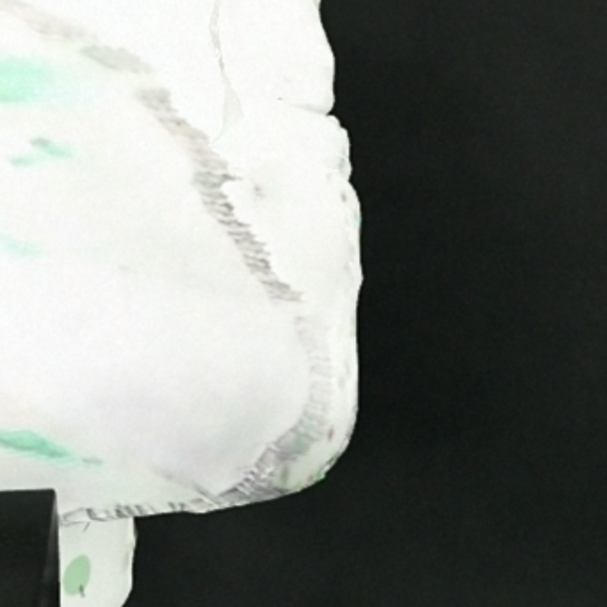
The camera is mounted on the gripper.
Which of the two, the surface at (588, 226) or the surface at (18, 38), is further from the camera?
A) the surface at (18, 38)
B) the surface at (588, 226)
B)
Does the surface at (458, 143) appear deeper in the image than the surface at (57, 390)?
A) Yes
B) No
A)
Estimate how far the surface at (57, 390) lies from the surface at (246, 113) in the physical scene.
A) 3.6 centimetres
B) 5.6 centimetres
C) 8.9 centimetres
B)
Find the distance between the surface at (186, 24) and the surface at (285, 408).
A) 14.0 centimetres
B) 1.6 centimetres
C) 3.3 centimetres
D) 6.8 centimetres
D)
